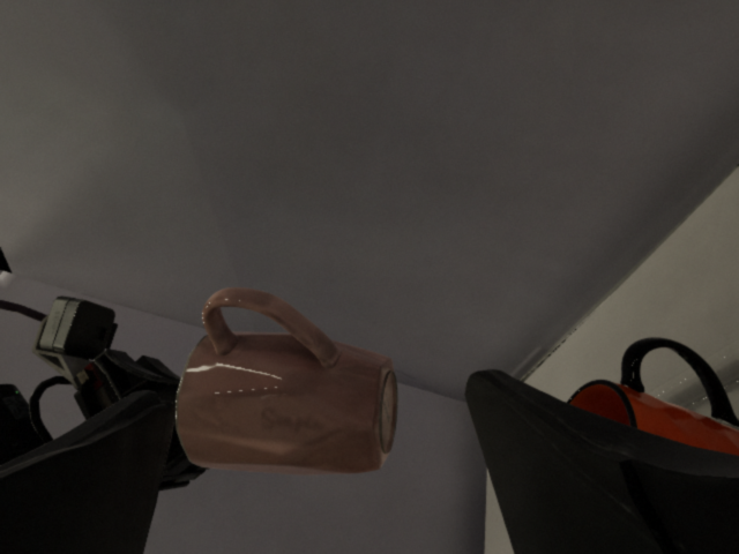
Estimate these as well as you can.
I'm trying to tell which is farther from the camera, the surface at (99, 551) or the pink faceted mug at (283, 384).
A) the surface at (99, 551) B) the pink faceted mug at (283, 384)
B)
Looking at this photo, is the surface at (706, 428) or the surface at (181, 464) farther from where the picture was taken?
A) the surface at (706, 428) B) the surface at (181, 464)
B)
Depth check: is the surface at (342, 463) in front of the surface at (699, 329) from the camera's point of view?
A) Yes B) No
A)
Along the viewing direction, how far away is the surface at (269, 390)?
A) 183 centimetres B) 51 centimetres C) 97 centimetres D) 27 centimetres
D)
